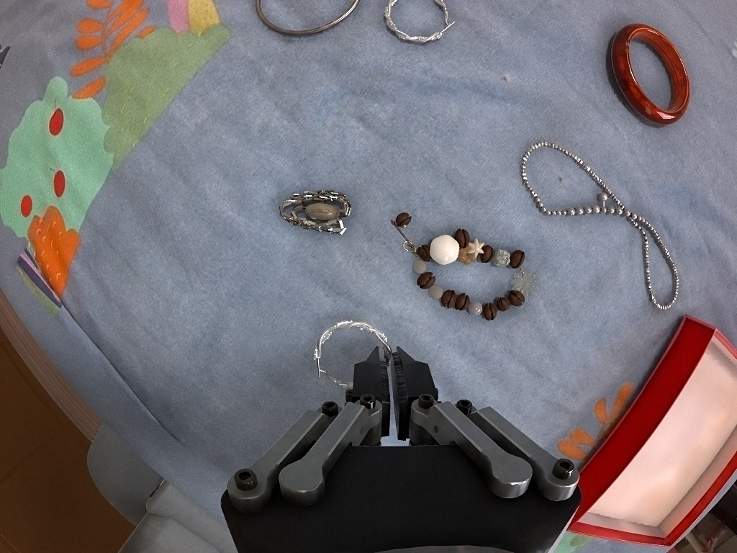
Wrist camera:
the brown beaded bracelet at (523, 287) camera distance: 9 inches
distance from camera to the silver twisted hoop at (346, 384): 7 inches
nearer to lens (the reddish-brown bangle at (634, 93) / the point at (403, 500)): the point at (403, 500)
the reddish-brown bangle at (634, 93) to the brown beaded bracelet at (523, 287) straight line: 6 inches
the silver metal jewelry at (332, 217) depth value: 9 inches
